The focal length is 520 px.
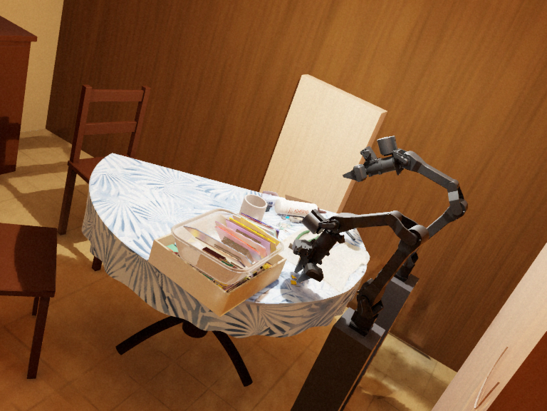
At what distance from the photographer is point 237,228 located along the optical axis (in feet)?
5.282

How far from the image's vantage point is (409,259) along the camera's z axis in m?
1.977

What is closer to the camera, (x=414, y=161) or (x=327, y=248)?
(x=327, y=248)

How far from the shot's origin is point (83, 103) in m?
2.473

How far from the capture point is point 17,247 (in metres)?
1.940

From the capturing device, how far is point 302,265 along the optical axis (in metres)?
1.683

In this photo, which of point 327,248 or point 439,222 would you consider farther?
point 439,222

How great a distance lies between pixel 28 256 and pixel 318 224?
1.097 m

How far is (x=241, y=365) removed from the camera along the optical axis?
2292 millimetres

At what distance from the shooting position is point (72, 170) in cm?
263.6

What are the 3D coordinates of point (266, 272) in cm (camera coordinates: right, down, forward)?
(-2.3, 21.2, 162.0)

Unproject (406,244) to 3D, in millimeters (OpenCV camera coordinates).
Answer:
(384, 112, 1488)

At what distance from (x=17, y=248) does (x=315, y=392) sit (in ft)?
3.988

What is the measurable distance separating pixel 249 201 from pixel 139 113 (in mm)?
1172

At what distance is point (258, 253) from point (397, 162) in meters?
0.724

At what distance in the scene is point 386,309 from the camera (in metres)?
2.047

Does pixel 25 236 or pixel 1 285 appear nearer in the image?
pixel 1 285
